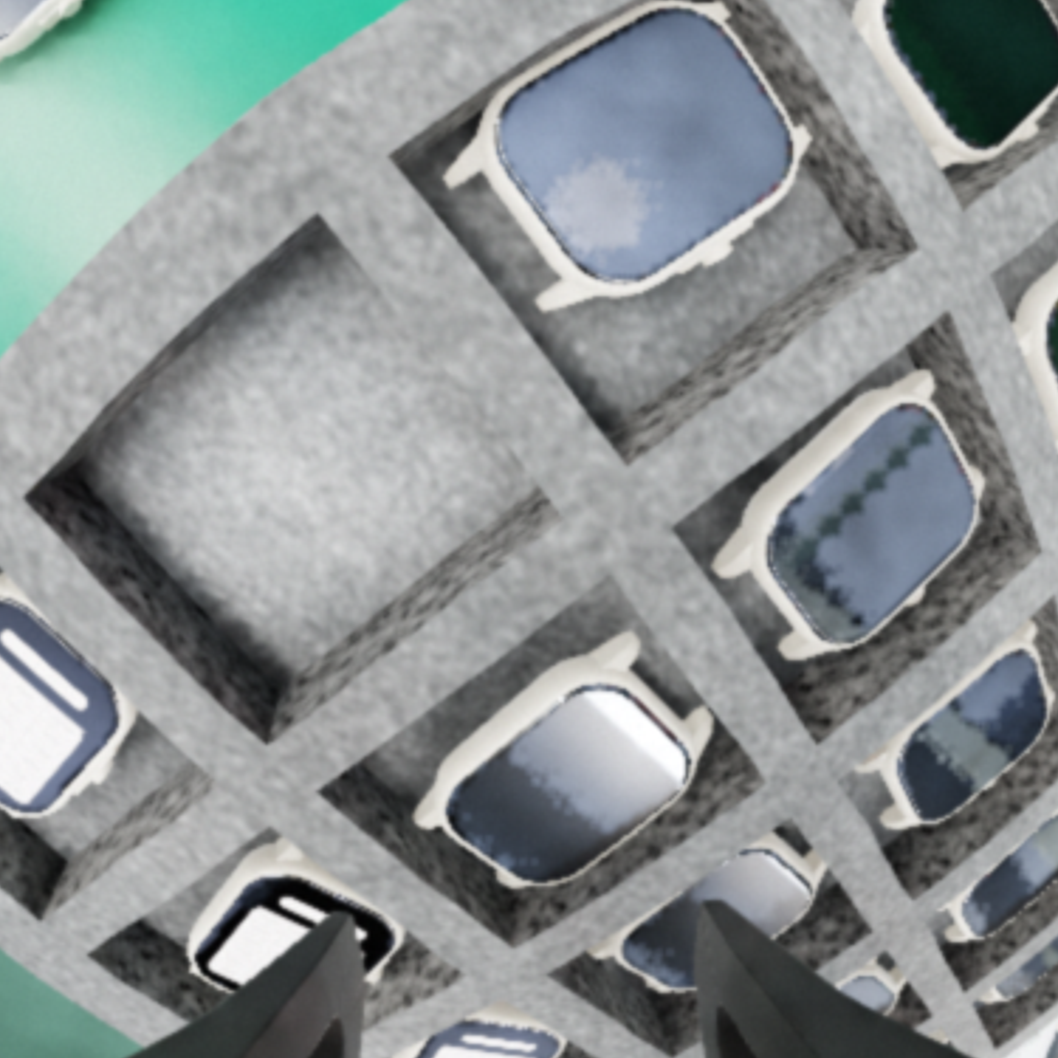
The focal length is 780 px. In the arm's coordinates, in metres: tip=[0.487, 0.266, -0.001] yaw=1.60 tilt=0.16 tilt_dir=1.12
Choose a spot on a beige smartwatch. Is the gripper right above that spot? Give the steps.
Beige smartwatch: pixel (591, 774)
Spot straight below the gripper: (491, 771)
Gap right in the image ≈ 0.018 m
Gap up in the image ≈ -0.004 m
Image right, in the arm's axes = (cos(yaw), sin(yaw)) = (cos(1.60), sin(1.60)) = (-0.029, 1.000)
Image up, in the arm's axes = (-sin(yaw), cos(yaw)) = (-1.000, -0.029)
Move = gap right × image right + gap up × image up = 0.018 × (-0.029, 1.000) + (-0.004) × (-1.000, -0.029) = (0.003, 0.018) m
Target = tip + move = (0.487, 0.266) + (0.003, 0.018) = (0.490, 0.284) m
Distance to move = √(0.003² + 0.018²) = 0.018 m
Lined up (within 0.02 m)? 0.018 < 0.02, so yes
